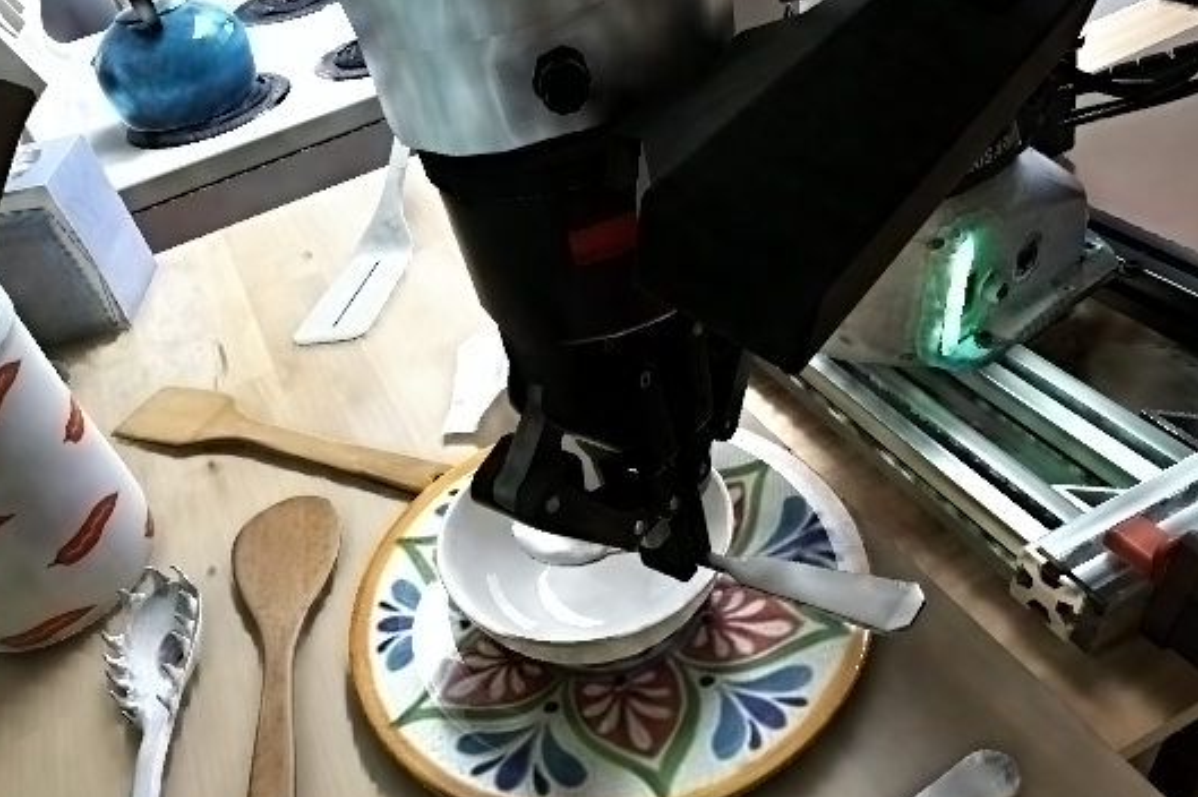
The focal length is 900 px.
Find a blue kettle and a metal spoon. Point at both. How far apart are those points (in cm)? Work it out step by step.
Blue kettle: at (161, 78), depth ≈ 105.1 cm
Metal spoon: at (854, 607), depth ≈ 28.1 cm
Difference in the image plane ≈ 76.1 cm
Depth difference = 105.1 - 28.1 = 77.0 cm
Total distance = sqrt(difference in the image plane^2 + depth difference^2) = sqrt(76.1^2 + 77.0^2) = 108.3 cm
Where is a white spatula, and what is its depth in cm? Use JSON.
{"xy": [354, 300], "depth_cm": 74.1}
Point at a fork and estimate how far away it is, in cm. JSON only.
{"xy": [968, 777], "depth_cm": 37.0}
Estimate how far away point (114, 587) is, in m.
0.535
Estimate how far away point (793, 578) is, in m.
0.302
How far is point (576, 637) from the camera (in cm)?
44.0
